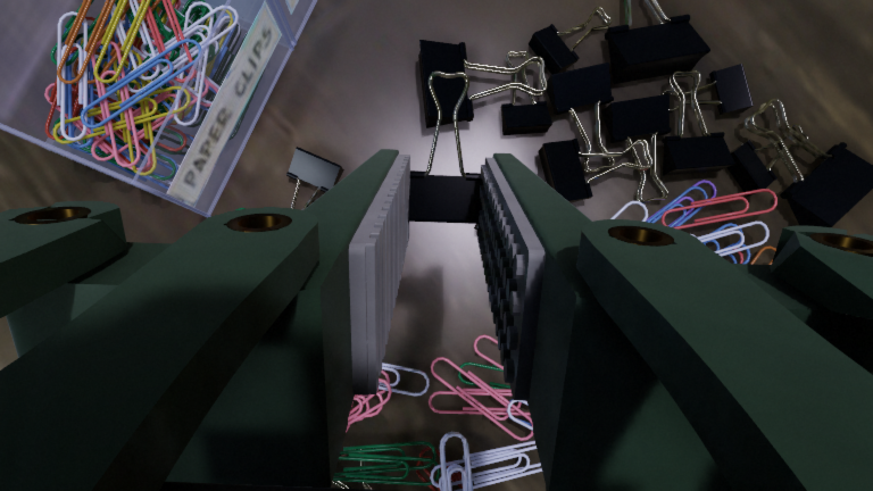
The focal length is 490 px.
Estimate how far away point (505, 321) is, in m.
0.068
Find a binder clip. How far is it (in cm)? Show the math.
Location: (466, 202)
Endpoints: (444, 222), (451, 72)
Size in the image = √((451 - 444)² + (222 - 72)²) = 150 px
True size ≈ 3.6 cm
Depth = focal length × true size / size in the image = 490 × 3.6 / 150 = 11.8 cm
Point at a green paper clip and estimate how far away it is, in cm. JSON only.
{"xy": [364, 450], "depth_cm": 18.1}
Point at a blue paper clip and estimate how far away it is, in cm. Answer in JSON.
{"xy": [157, 59], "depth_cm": 17.2}
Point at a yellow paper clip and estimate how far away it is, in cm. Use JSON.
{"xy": [108, 36], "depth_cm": 17.1}
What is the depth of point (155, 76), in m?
0.173
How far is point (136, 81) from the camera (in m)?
0.181
